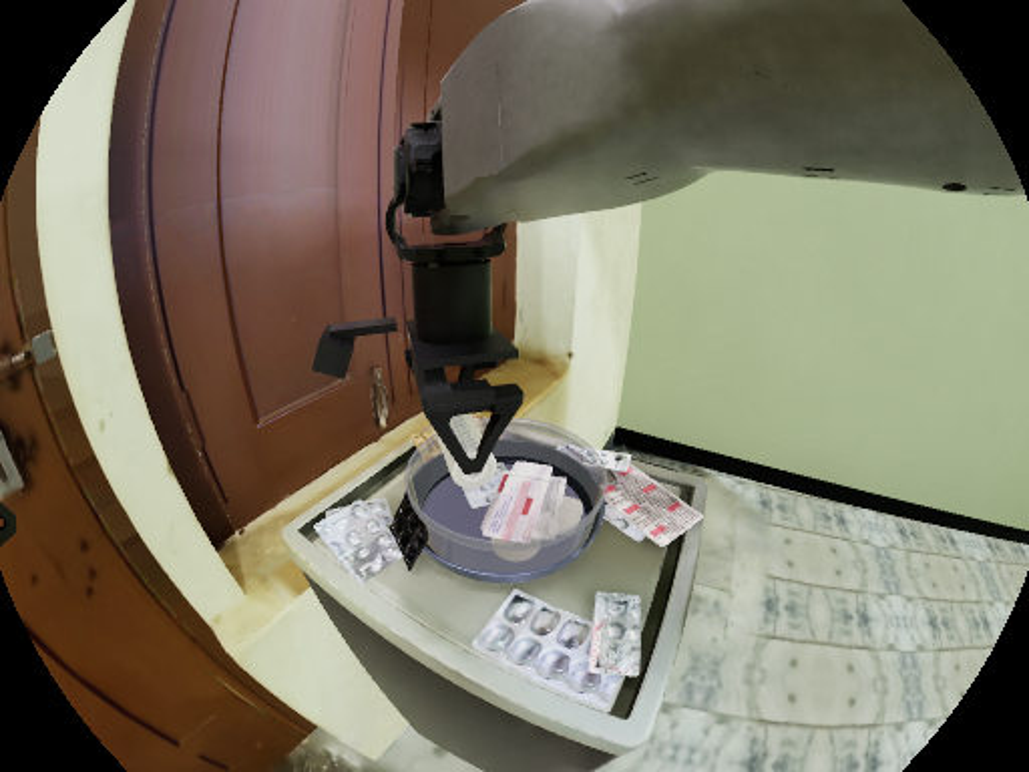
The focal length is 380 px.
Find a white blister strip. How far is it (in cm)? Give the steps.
Position in the image: (531, 483)
Opposite edges: (500, 495), (540, 508)
Span in the image = √((540 - 500)² + (508 - 495)²) = 42 px
Physical span ≈ 4.1 cm
Depth = focal length · physical span / span in the image = 380 · 4.1 / 42 = 37.1 cm
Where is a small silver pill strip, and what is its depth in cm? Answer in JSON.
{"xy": [609, 622], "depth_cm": 24.6}
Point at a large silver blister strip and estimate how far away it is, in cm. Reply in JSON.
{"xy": [561, 642], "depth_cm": 23.7}
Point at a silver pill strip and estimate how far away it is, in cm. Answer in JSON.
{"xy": [354, 549], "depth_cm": 30.3}
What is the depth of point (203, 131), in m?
0.265
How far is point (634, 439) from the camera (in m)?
1.879
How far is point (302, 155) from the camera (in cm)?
39.8
